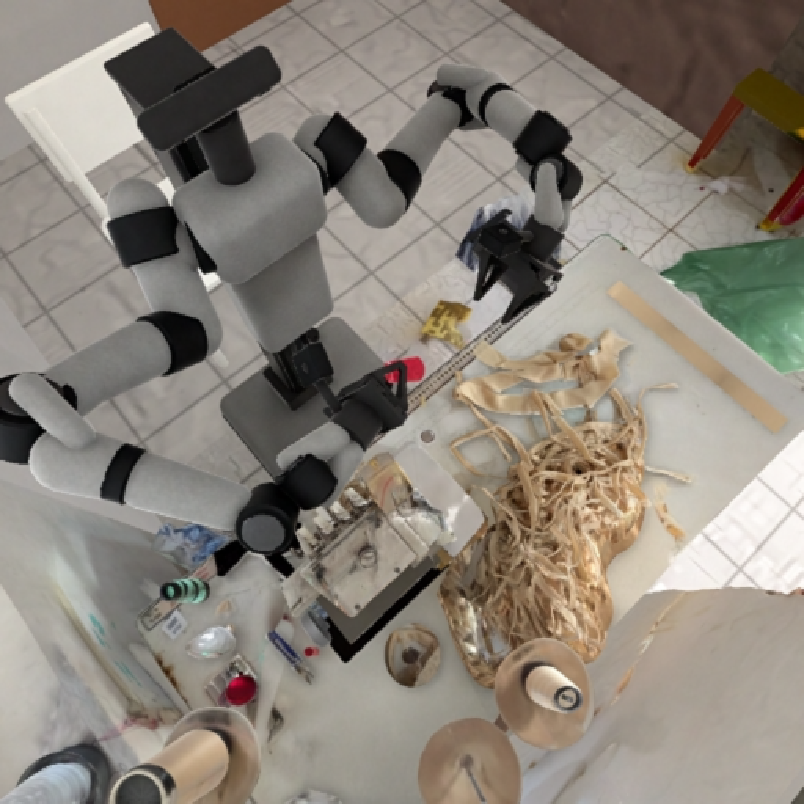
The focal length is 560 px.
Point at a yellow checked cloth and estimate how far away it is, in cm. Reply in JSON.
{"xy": [445, 325], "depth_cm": 193.6}
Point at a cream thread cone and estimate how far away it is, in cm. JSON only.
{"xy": [539, 680], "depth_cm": 67.5}
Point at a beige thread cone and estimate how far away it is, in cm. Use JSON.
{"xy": [186, 762], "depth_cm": 57.7}
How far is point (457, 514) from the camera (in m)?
0.910
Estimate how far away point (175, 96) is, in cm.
62.8
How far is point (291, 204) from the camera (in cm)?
78.8
